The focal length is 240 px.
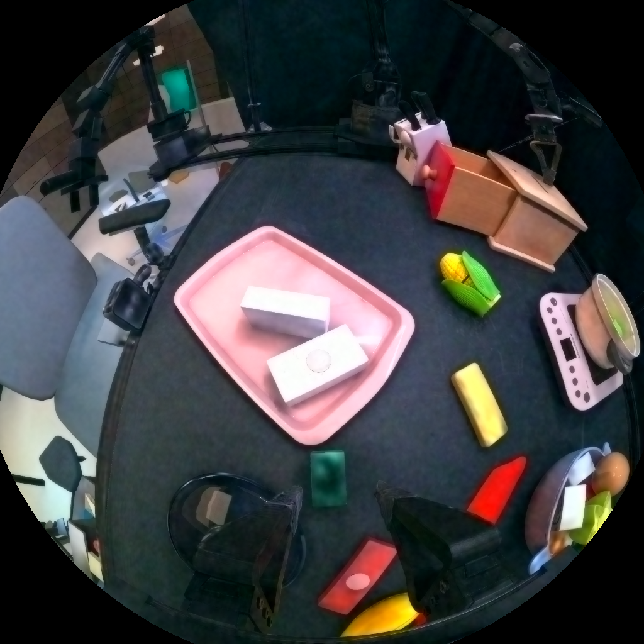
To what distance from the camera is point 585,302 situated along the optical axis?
0.523 ft

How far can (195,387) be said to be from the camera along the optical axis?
19.0cm

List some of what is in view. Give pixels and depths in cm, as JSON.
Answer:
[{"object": "white rectangular block", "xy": [304, 312], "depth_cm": 18.1}, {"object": "toy corn cob", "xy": [478, 275], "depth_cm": 19.6}, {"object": "round pot", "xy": [585, 311], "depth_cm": 15.6}, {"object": "wooden box", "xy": [516, 223], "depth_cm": 23.5}]

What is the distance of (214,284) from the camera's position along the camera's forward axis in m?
0.24

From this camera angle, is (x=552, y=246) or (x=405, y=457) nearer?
(x=405, y=457)

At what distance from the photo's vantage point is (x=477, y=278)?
196mm

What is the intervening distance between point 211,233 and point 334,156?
1.030ft

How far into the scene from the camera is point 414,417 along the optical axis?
17.7 centimetres

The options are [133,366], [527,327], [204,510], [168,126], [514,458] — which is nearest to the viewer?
[204,510]

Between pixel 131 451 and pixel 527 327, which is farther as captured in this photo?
pixel 527 327

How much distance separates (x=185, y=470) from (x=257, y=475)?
66mm

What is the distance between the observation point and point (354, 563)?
0.358ft

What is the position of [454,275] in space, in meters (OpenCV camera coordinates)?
(0.134, -0.047, 0.213)

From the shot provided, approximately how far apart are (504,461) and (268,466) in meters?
0.21

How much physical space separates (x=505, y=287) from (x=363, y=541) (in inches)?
12.65

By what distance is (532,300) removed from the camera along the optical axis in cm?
23.7

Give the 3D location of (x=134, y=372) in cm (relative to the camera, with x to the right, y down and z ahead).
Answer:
(-19.8, 5.4, 19.4)

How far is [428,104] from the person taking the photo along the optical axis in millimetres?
219
